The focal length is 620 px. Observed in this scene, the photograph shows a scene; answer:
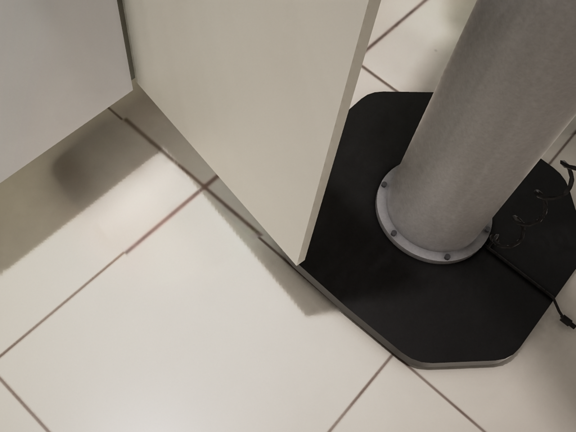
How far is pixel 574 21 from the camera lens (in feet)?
2.029

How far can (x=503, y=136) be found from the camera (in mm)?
783

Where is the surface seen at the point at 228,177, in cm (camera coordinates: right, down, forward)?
(-8.3, -5.4, 86.2)

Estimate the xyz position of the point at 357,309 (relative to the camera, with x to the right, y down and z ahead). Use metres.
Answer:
(0.114, 0.155, 1.018)

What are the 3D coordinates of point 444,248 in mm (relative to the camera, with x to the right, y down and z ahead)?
(268, 56, 1060)

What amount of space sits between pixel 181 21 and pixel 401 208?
19.74 inches

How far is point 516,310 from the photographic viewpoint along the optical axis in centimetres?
104.6

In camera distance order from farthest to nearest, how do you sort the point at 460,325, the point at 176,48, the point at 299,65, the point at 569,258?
1. the point at 569,258
2. the point at 460,325
3. the point at 176,48
4. the point at 299,65

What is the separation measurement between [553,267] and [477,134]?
418mm

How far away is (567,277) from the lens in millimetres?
1087

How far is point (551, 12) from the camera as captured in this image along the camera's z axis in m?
0.624

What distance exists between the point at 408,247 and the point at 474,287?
131mm

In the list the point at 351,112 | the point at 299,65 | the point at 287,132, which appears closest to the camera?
the point at 299,65

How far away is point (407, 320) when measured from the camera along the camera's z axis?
40.08 inches

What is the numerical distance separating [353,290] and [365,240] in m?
0.098

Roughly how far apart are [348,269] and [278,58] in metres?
0.539

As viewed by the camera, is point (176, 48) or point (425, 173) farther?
point (425, 173)

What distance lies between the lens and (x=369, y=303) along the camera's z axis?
1.026 metres

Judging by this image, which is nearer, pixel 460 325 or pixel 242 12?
pixel 242 12

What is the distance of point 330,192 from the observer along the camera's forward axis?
1122 mm

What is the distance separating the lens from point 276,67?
594 millimetres

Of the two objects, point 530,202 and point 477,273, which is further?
point 530,202

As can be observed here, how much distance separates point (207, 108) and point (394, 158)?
1.613 ft
